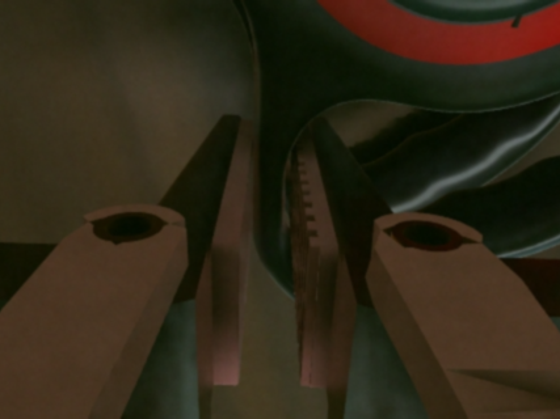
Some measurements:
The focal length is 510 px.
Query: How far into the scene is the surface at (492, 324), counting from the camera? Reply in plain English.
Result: I'd say 1.3 inches.
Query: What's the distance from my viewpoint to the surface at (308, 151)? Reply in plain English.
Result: Looks like 3.4 inches.
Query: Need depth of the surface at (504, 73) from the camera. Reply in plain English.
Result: It's about 3.0 inches away.
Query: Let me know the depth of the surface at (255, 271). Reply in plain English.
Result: It's roughly 8.6 inches from the lens.
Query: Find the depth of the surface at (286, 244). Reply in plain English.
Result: Estimated at 4.2 inches.
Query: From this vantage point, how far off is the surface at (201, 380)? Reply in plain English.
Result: About 1.9 inches from the camera.
